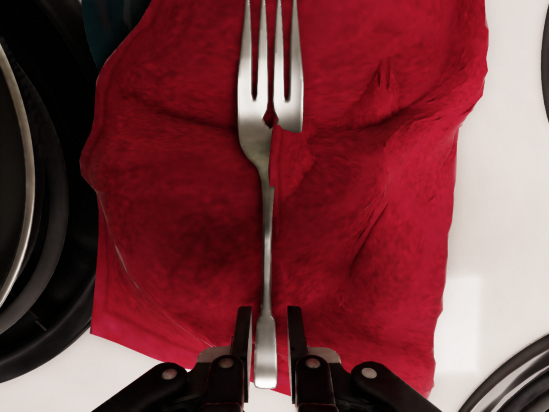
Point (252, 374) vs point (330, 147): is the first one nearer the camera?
Nope.
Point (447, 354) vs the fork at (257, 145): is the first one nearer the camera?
Nope.
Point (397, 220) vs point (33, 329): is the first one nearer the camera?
Yep.
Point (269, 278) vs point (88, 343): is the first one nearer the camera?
Yep.
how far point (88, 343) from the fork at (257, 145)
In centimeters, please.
14.3
